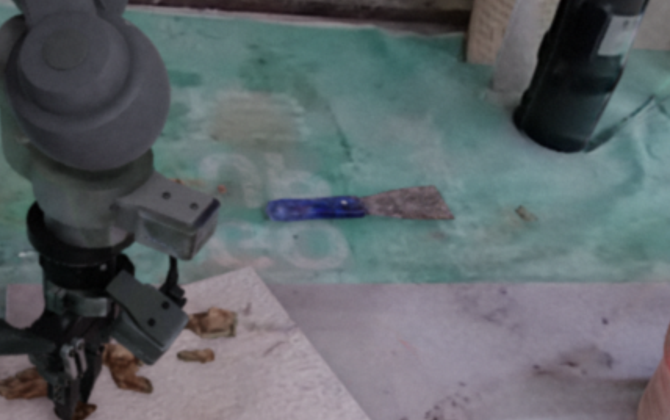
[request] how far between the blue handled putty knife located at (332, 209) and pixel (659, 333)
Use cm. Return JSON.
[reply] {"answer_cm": 37.5}
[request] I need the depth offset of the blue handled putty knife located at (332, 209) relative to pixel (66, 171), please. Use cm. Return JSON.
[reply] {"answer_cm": 45.6}
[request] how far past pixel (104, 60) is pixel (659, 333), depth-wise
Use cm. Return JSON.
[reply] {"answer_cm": 47.4}
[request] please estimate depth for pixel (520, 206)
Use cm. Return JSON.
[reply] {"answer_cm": 119.1}
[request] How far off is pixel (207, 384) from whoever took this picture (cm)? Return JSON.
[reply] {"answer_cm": 87.0}
